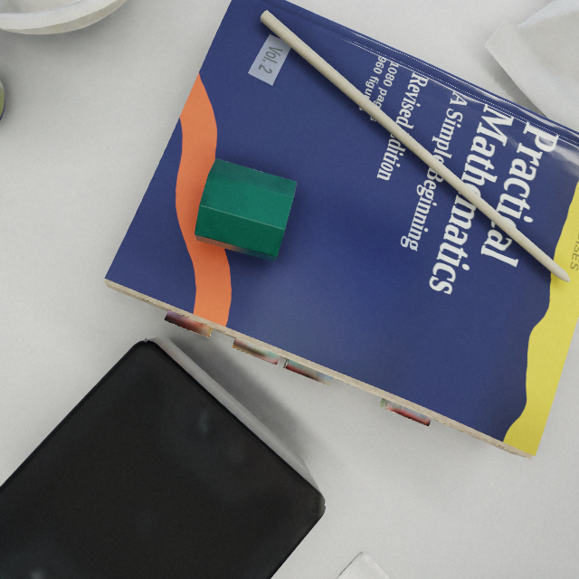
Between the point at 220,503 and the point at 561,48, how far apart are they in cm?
32.5

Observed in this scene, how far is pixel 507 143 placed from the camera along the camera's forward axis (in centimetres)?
30.7

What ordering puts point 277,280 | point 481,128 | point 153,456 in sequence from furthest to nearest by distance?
point 481,128, point 277,280, point 153,456

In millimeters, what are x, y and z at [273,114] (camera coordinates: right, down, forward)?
(-9, -94, 295)

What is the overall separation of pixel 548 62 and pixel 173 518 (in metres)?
0.336

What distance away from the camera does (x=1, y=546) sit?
234mm

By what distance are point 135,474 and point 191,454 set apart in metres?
0.026

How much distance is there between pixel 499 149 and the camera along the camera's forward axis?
1.004 ft

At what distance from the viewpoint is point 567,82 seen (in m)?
0.344

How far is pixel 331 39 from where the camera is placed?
11.95 inches

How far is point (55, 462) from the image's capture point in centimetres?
24.1

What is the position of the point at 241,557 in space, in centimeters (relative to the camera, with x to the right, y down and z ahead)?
(-2.2, 11.9, 24.5)

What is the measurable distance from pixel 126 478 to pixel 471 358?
181mm

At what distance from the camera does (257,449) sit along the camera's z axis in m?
0.252

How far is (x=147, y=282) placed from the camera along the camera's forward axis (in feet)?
0.908

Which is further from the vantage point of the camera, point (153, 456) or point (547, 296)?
point (547, 296)

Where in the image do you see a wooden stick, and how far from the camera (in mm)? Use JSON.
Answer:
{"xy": [507, 226], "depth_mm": 294}

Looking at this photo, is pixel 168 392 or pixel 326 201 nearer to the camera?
pixel 168 392
